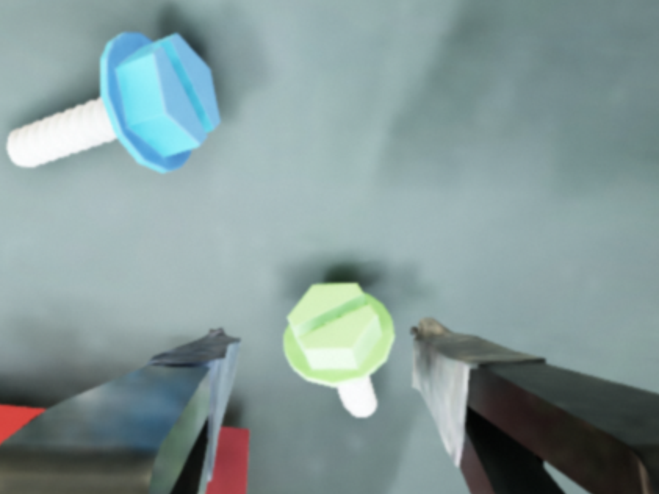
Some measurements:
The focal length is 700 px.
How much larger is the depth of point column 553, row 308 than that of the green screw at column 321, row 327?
I'd say 32 mm.
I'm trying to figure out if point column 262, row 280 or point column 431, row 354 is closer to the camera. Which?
Should be point column 431, row 354.
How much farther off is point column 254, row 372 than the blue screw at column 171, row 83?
91 mm more distance.
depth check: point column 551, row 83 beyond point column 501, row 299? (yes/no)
no
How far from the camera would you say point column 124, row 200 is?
About 208 mm from the camera.
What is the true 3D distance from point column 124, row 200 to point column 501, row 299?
Best guess: 126 mm.
